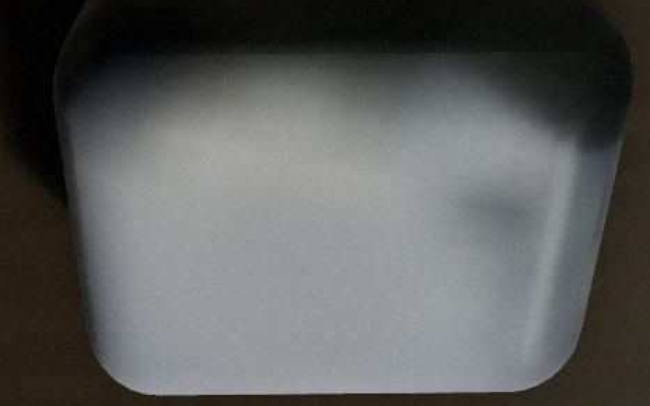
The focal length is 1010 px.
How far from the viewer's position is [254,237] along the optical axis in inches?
4.45

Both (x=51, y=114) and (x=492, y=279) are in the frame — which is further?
(x=51, y=114)

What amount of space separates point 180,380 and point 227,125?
0.037m

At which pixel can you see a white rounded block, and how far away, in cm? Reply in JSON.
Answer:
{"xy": [455, 140], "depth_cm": 10.6}

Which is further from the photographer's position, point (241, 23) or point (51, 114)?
point (51, 114)

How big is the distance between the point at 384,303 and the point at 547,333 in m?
0.021

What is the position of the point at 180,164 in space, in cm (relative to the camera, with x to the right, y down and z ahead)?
(-1.5, -0.4, 10.8)

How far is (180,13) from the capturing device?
106 mm

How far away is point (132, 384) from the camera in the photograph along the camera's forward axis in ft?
0.417

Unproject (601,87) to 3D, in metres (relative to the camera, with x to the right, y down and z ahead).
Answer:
(0.029, -0.012, 0.105)

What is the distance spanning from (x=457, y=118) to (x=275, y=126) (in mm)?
19

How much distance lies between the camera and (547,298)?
0.118 meters

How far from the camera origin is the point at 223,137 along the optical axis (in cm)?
10.6

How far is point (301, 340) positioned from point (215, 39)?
1.51 inches

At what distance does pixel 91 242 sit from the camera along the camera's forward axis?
0.380ft

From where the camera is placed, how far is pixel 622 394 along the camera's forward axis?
0.549 feet

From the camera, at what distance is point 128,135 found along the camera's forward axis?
0.347 feet
